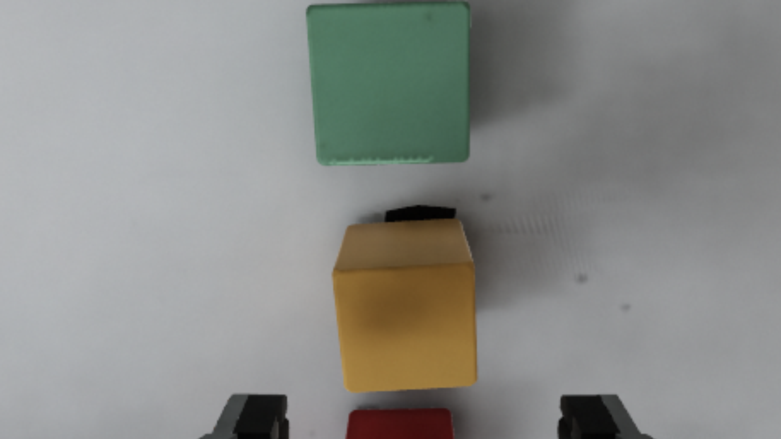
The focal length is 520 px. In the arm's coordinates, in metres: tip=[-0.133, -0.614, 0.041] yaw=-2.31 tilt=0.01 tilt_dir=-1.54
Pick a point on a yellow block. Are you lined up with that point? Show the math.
Yellow block: pixel (385, 335)
Where the gripper would land: (420, 349)
Error right in the picture ≈ -0.012 m
Error up in the picture ≈ 0.005 m
Picture right, in the arm's axes = (cos(yaw), sin(yaw)) = (cos(-2.31), sin(-2.31)) = (-0.674, -0.739)
Picture up, in the arm's axes = (-sin(yaw), cos(yaw)) = (0.739, -0.674)
Move = error right · picture right + error up · picture up = -0.012 · (-0.674, -0.739) + 0.005 · (0.739, -0.674) = (0.012, 0.005) m
Goal = tip + move = (-0.133, -0.614) + (0.012, 0.005) = (-0.121, -0.609) m
Distance to move = √(0.012² + 0.005²) = 0.013 m
Lined up (within 0.02 m)? 0.013 < 0.02, so yes
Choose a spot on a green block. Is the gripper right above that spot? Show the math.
Green block: pixel (419, 52)
Where the gripper would land: (420, 349)
Error right in the picture ≈ -0.001 m
Error up in the picture ≈ 0.098 m
Picture right, in the arm's axes = (cos(yaw), sin(yaw)) = (cos(-2.31), sin(-2.31)) = (-0.674, -0.739)
Picture up, in the arm's axes = (-sin(yaw), cos(yaw)) = (0.739, -0.674)
Move = error right · picture right + error up · picture up = -0.001 · (-0.674, -0.739) + 0.098 · (0.739, -0.674) = (0.073, -0.065) m
Goal = tip + move = (-0.133, -0.614) + (0.073, -0.065) = (-0.060, -0.679) m
Distance to move = √(0.073² + (-0.065)²) = 0.098 m
Lined up (within 0.02 m)? 0.098 ≥ 0.02, so no
